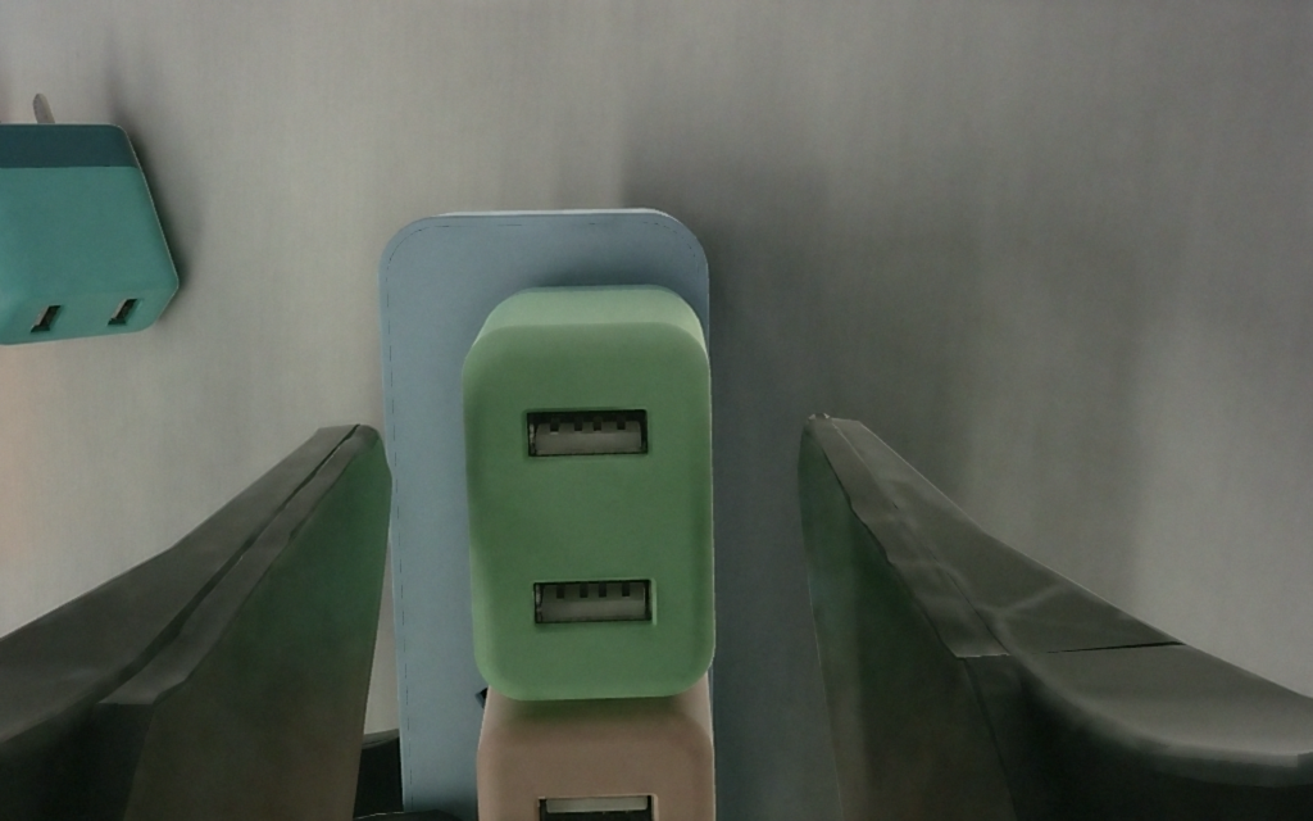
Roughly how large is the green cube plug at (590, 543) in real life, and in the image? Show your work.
Actual size: about 4.8 cm
Edges: (582, 286), (596, 697)
Size in pixels = sqrt((596 - 582)^2 + (697 - 286)^2) = 411 px
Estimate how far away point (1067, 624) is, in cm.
9.0
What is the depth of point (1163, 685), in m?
0.079
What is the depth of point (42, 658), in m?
0.086
